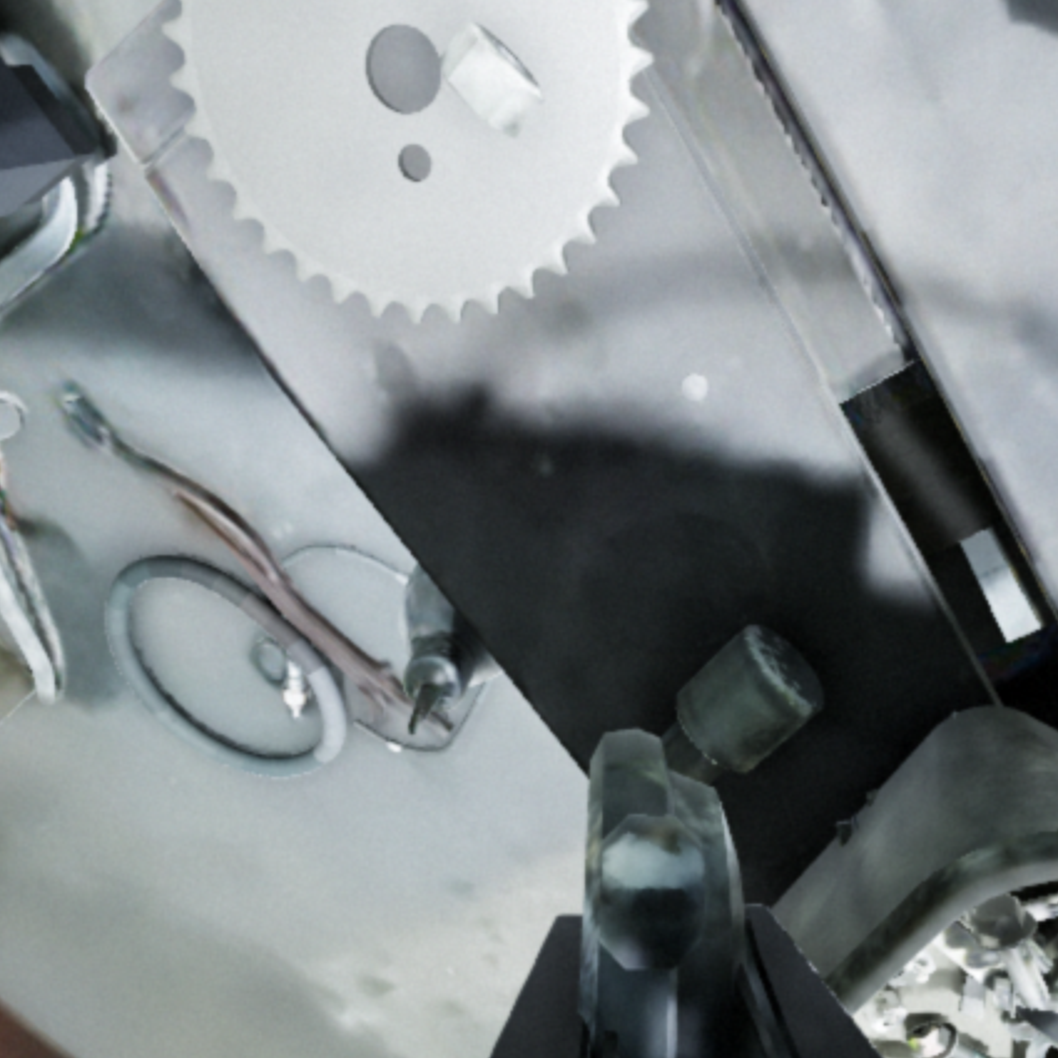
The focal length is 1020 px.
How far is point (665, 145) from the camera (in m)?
0.15
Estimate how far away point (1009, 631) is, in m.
0.54
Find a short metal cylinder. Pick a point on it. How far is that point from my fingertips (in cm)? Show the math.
Where the fingertips would meet: pixel (669, 970), depth ≈ 11.2 cm
Short metal cylinder: pixel (765, 700), depth ≈ 17.3 cm
Ahead = object depth − fingertip depth = 17.3 − 11.2 = 6.1 cm
Right of the fingertips ≈ 2.0 cm
Down from the fingertips ≈ -2.7 cm
Straight-line distance = √(ahead² + right² + down²) = √(6.1² + 2.0² + (-2.7)²) = 7.0 cm
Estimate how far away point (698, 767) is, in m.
0.18
